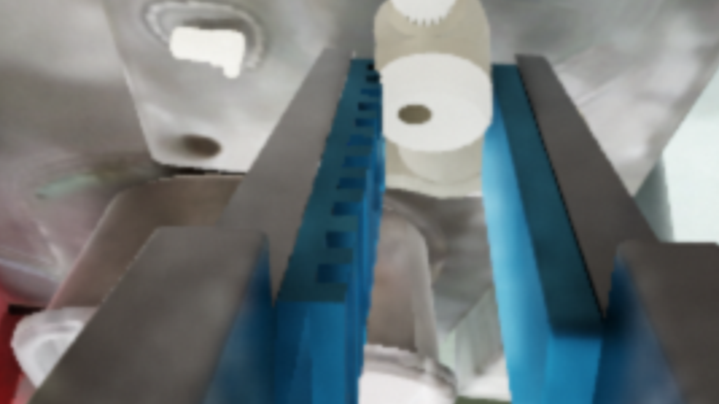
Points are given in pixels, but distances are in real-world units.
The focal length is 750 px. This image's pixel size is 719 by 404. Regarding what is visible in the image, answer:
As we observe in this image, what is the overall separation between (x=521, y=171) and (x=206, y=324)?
0.033m

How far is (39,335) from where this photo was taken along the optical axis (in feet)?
0.742

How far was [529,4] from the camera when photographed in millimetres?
113

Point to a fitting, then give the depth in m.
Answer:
(418, 25), 0.078 m

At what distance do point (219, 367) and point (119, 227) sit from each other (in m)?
0.223

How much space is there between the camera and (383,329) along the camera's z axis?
22.6 centimetres

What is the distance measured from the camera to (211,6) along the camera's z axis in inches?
4.86

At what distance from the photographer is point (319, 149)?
0.062 metres

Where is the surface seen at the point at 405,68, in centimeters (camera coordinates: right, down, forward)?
(0.5, -1.4, 7.7)

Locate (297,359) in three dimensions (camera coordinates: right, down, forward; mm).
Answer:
(-3, 9, 45)

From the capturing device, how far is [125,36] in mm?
133

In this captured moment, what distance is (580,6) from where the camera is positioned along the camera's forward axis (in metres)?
0.112

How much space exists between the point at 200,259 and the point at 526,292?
0.078 feet

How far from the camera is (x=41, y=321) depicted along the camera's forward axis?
22.5 centimetres
